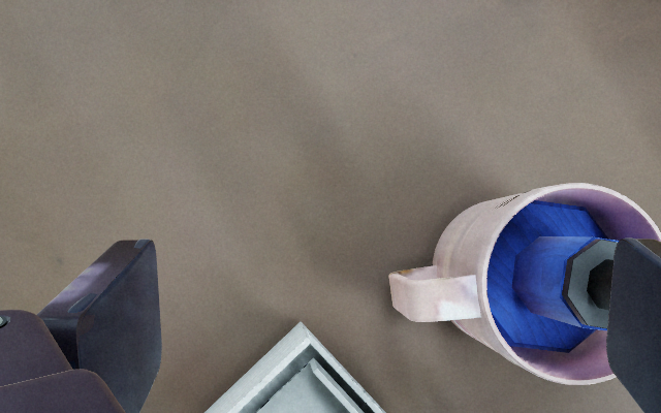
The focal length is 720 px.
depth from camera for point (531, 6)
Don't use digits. three hundred ninety-five millimetres
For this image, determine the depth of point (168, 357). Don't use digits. three hundred sixty-nine millimetres
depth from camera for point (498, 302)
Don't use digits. three hundred nineteen millimetres
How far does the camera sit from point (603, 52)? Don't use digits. three hundred ninety-eight millimetres
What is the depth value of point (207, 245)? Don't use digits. three hundred seventy-three millimetres
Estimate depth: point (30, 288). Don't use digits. three hundred sixty-four millimetres
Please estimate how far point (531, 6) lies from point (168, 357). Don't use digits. two hundred sixty-nine millimetres
